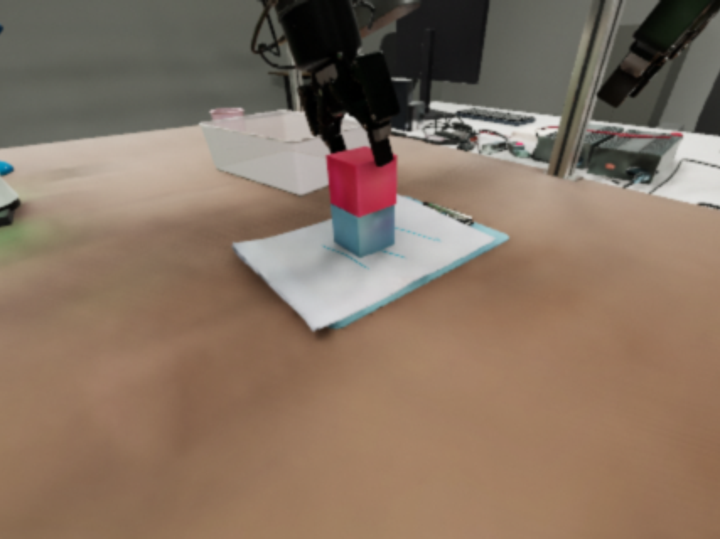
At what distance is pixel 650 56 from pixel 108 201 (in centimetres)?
80.9

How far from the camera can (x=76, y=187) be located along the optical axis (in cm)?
73.9

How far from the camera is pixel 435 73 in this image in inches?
52.99

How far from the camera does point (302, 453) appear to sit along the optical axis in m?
0.24

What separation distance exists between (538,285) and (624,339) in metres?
0.10

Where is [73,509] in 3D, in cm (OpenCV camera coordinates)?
(-17.4, 14.7, 21.6)

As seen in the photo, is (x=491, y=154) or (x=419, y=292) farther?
(x=491, y=154)

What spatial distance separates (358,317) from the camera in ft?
1.16

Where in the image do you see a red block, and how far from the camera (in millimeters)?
(373, 187), 404 millimeters

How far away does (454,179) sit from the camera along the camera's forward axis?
728 mm

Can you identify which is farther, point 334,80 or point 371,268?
point 371,268

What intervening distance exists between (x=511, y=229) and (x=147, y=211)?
61.6cm

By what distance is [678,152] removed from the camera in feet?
2.90

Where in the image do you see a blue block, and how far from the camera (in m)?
(381, 231), 0.448 m

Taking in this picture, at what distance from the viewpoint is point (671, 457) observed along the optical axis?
0.23 m

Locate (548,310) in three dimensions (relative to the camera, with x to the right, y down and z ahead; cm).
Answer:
(20.0, 4.4, 35.6)

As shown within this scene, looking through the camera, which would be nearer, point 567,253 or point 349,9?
point 349,9

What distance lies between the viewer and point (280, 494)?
21.7cm

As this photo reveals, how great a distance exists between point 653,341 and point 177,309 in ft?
1.57

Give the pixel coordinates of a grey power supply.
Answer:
[648,159]
